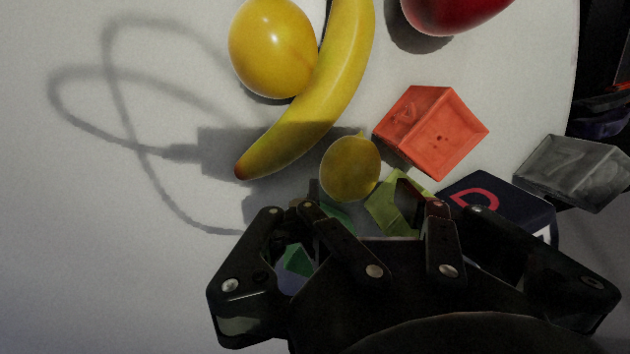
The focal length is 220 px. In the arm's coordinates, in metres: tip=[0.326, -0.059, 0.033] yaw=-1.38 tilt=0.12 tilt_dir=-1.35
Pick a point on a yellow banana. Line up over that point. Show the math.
Yellow banana: pixel (355, 43)
Where the gripper would land: (340, 164)
Gap right in the picture ≈ -0.003 m
Gap up in the picture ≈ 0.100 m
Picture right, in the arm's axes = (cos(yaw), sin(yaw)) = (cos(-1.38), sin(-1.38)) = (0.190, -0.982)
Picture up, in the arm's axes = (-sin(yaw), cos(yaw)) = (0.982, 0.190)
Move = gap right × picture right + gap up × picture up = -0.003 × (0.190, -0.982) + 0.100 × (0.982, 0.190) = (0.098, 0.022) m
New position = tip + move = (0.326, -0.059) + (0.098, 0.022) = (0.424, -0.037) m
Distance to move = √(0.098² + 0.022²) = 0.100 m
Lined up to begin with (within 0.02 m)? 0.100 ≥ 0.02, so no
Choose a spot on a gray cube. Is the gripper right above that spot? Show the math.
Gray cube: pixel (581, 174)
Where the gripper would land: (340, 164)
Gap right in the picture ≈ 0.217 m
Gap up in the picture ≈ -0.002 m
Picture right, in the arm's axes = (cos(yaw), sin(yaw)) = (cos(-1.38), sin(-1.38)) = (0.190, -0.982)
Picture up, in the arm's axes = (-sin(yaw), cos(yaw)) = (0.982, 0.190)
Move = gap right × picture right + gap up × picture up = 0.217 × (0.190, -0.982) + (-0.002) × (0.982, 0.190) = (0.039, -0.213) m
New position = tip + move = (0.326, -0.059) + (0.039, -0.213) = (0.365, -0.272) m
Distance to move = √(0.039² + (-0.213)²) = 0.217 m
Lined up (within 0.02 m)? 0.217 ≥ 0.02, so no
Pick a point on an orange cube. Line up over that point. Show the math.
Orange cube: pixel (430, 141)
Where the gripper would land: (340, 164)
Gap right in the picture ≈ 0.057 m
Gap up in the picture ≈ 0.035 m
Picture right, in the arm's axes = (cos(yaw), sin(yaw)) = (cos(-1.38), sin(-1.38)) = (0.190, -0.982)
Picture up, in the arm's axes = (-sin(yaw), cos(yaw)) = (0.982, 0.190)
Move = gap right × picture right + gap up × picture up = 0.057 × (0.190, -0.982) + 0.035 × (0.982, 0.190) = (0.045, -0.049) m
New position = tip + move = (0.326, -0.059) + (0.045, -0.049) = (0.371, -0.108) m
Distance to move = √(0.045² + (-0.049)²) = 0.067 m
Lined up to begin with (within 0.02 m)? 0.067 ≥ 0.02, so no
